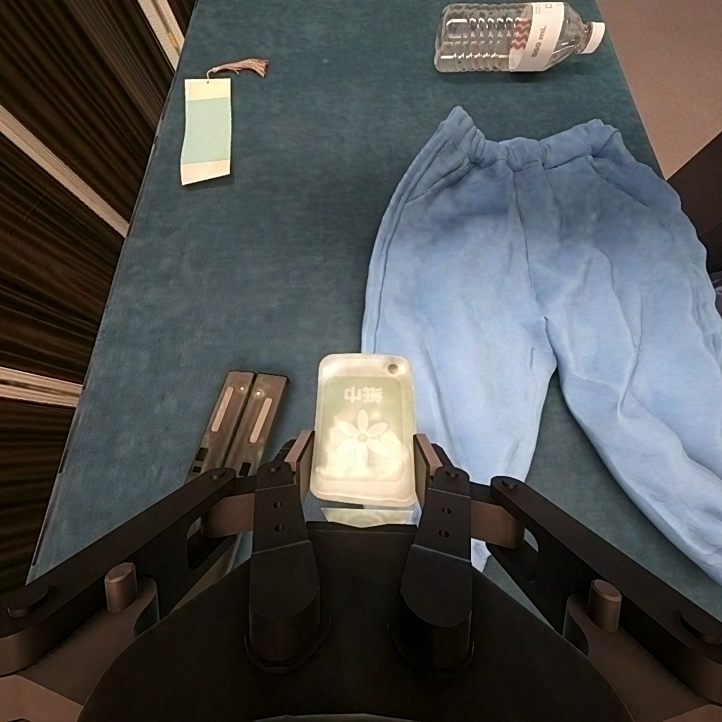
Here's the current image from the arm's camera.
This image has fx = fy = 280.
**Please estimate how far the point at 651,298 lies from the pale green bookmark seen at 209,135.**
59.2 cm

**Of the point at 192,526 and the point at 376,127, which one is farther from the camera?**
the point at 376,127

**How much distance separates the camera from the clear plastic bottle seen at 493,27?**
37.9 cm

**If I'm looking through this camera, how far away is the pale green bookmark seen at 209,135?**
40.7 cm

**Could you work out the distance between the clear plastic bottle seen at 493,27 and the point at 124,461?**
69.0 cm

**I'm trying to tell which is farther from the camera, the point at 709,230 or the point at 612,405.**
the point at 709,230

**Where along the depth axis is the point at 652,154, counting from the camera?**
38.2 cm

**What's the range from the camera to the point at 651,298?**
29.7 cm

